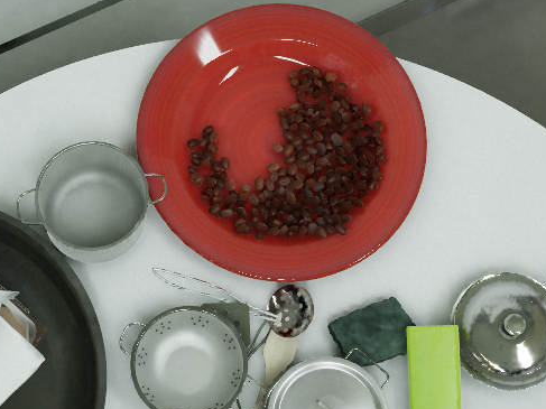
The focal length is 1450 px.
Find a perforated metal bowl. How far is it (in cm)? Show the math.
Pixel: (186, 341)
Opposite edges: (136, 389), (245, 348)
Size in pixels = sqrt((245 - 136)^2 + (389 - 348)^2) = 116 px
Real size: about 9.6 cm
Distance = focal length * real size / size in pixels = 1450 * 9.6 / 116 = 120.0 cm
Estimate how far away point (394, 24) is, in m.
2.10
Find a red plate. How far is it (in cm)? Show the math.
Pixel: (211, 80)
Opposite edges: (234, 10), (331, 275)
Size in pixels = sqrt((331 - 234)^2 + (275 - 10)^2) = 282 px
Real size: about 25.8 cm
Distance = focal length * real size / size in pixels = 1450 * 25.8 / 282 = 132.7 cm
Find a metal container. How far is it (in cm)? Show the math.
Pixel: (90, 210)
Opposite edges: (57, 248), (125, 151)
Size in pixels = sqrt((125 - 57)^2 + (248 - 151)^2) = 118 px
Real size: about 10.1 cm
Distance = focal length * real size / size in pixels = 1450 * 10.1 / 118 = 124.1 cm
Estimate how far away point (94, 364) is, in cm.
119.4
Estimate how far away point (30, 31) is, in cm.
150.4
